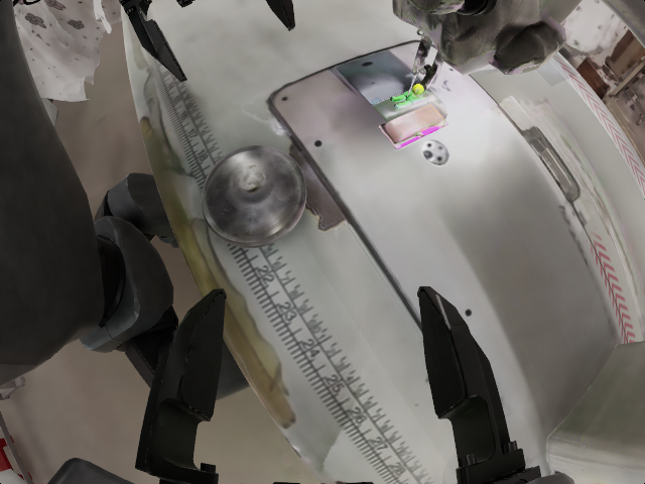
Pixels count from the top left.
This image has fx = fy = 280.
### Nearer to camera: the shiny silver round disc at pixel (x=263, y=189), or point (x=341, y=31)?
A) the shiny silver round disc at pixel (x=263, y=189)
B) point (x=341, y=31)
A)

### Nearer to camera: point (x=337, y=287), or point (x=175, y=253)?
A) point (x=337, y=287)
B) point (x=175, y=253)
A)

### Nearer to camera: point (x=520, y=189), or point (x=115, y=393)?
A) point (x=520, y=189)
B) point (x=115, y=393)
A)

